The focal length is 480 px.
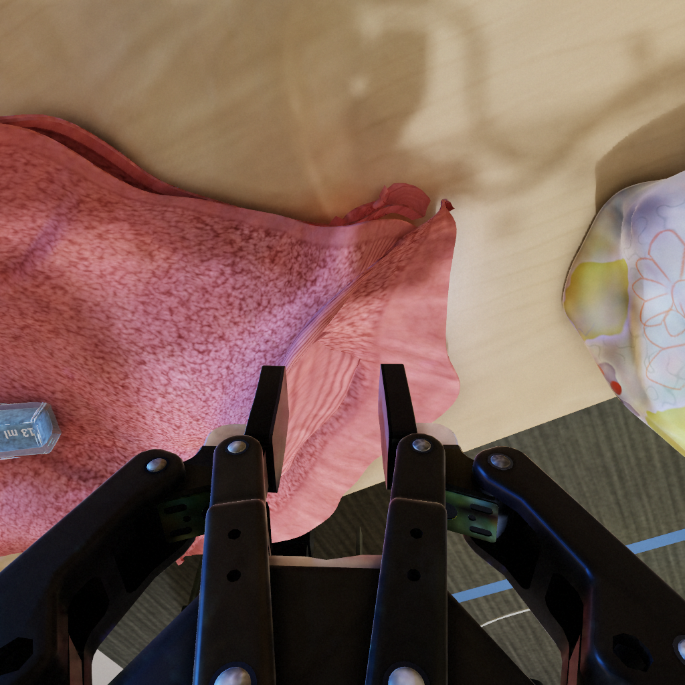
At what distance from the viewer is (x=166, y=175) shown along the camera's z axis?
0.857 ft

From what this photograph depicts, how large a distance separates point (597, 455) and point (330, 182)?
133.4cm

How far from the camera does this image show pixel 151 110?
24.6 cm

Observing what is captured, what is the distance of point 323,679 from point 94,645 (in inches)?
2.23

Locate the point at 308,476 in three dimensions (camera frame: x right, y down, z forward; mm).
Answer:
(-24, 95, 343)

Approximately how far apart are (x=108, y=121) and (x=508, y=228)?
221mm

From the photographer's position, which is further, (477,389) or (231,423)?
(477,389)

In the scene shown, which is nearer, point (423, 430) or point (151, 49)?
point (423, 430)

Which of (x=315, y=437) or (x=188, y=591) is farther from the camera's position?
(x=188, y=591)

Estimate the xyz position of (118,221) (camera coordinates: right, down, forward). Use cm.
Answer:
(-11.6, -6.3, 24.9)

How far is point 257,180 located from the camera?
0.262 metres

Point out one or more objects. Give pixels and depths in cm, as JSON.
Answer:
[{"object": "blue nail polish bottle", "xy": [29, 426], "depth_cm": 30.3}]

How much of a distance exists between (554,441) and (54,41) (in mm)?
1348

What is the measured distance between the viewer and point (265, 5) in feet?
0.736

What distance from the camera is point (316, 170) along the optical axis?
0.850 feet

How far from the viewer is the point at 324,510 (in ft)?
1.185

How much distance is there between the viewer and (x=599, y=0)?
0.222 meters

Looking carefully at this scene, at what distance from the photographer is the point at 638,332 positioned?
24.6 centimetres
